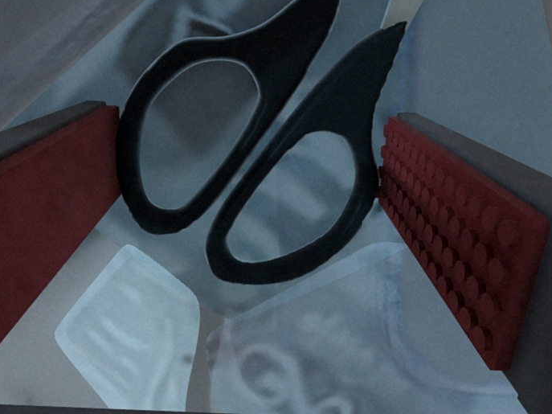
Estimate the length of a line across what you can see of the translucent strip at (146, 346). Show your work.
Physical size ≈ 3.7 cm
Opposite edges: (83, 294), (188, 380)
Size in pixels = sqrt((188 - 83)^2 + (380 - 294)^2) = 136 px
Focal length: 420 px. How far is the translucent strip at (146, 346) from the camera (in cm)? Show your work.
Depth = focal length * physical size / size in pixels = 420 * 3.7 / 136 = 11.4 cm
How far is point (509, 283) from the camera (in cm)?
5.1
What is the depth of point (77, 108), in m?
0.088
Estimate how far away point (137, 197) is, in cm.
10.1
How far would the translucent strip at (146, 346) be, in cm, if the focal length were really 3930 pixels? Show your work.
Depth = focal length * physical size / size in pixels = 3930 * 3.7 / 136 = 106.9 cm
